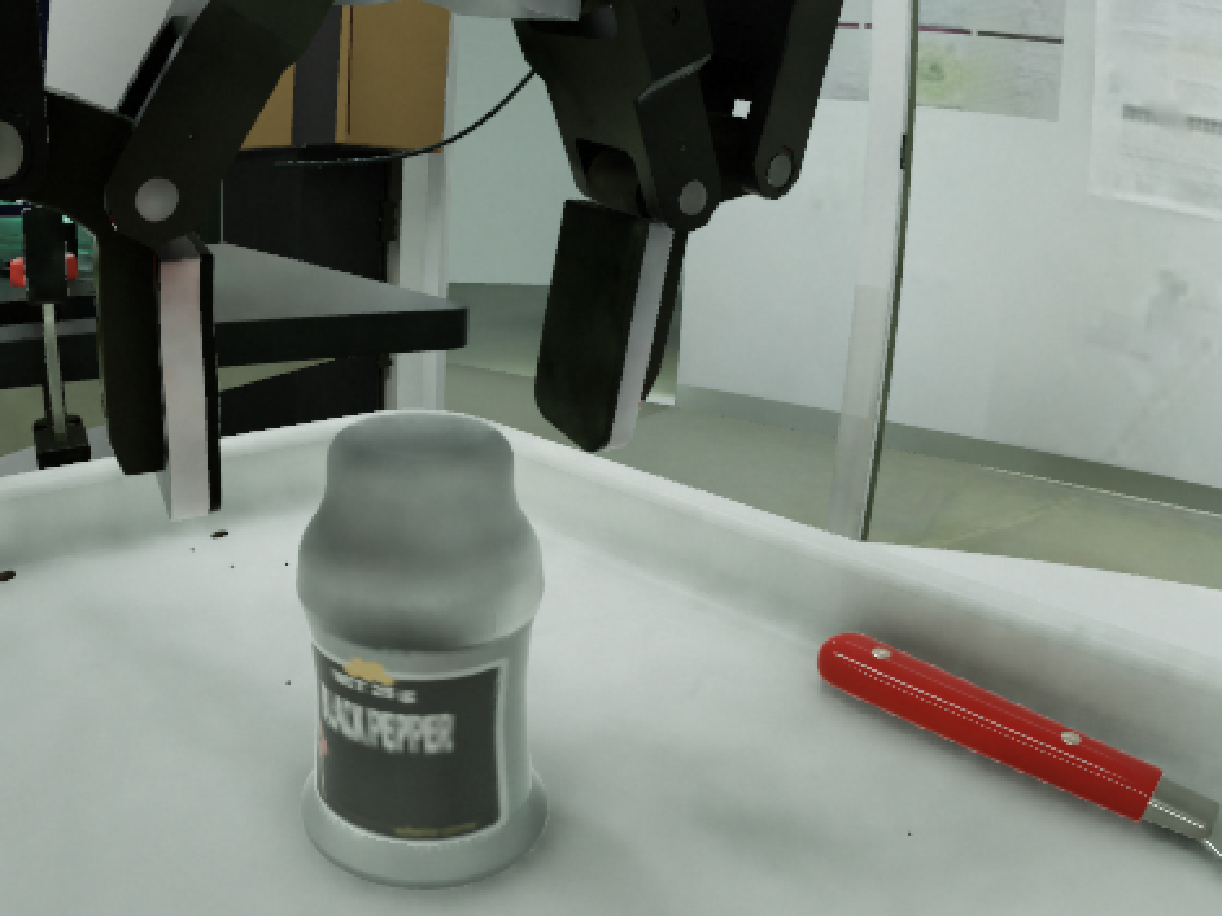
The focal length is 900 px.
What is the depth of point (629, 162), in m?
0.135
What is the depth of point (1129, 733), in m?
0.164
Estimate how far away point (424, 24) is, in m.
1.856
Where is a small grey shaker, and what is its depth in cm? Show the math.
Location: (424, 771)
Opposite edges: (311, 652), (528, 650)
Size in the image = √((528 - 311)² + (652 - 650)²) = 217 px
Real size ≈ 3.3 cm
Distance from the camera = focal length × real size / size in the image = 900 × 3.3 / 217 = 13.7 cm
